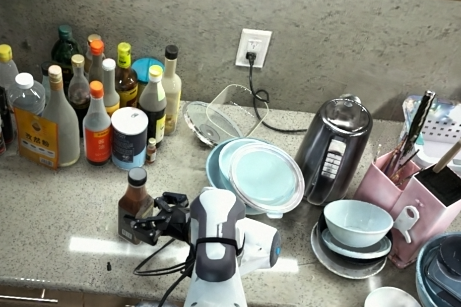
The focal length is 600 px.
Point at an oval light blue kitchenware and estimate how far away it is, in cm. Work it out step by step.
Location: (261, 179)
Edges: (231, 155), (300, 201)
Size in pixels = √((300 - 231)² + (201 - 155)²) = 83 px
Actual size ≈ 19.1 cm
Depth = focal length × actual size / size in pixels = 600 × 19.1 / 83 = 138.1 cm
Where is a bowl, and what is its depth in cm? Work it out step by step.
Location: (357, 232)
Edges: (325, 218), (389, 229)
Size in pixels = √((389 - 325)² + (229 - 218)²) = 65 px
Actual size ≈ 13.6 cm
Depth = focal length × actual size / size in pixels = 600 × 13.6 / 65 = 125.5 cm
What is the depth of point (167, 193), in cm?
132.4
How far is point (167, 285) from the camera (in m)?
1.326
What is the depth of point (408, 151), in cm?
137.8
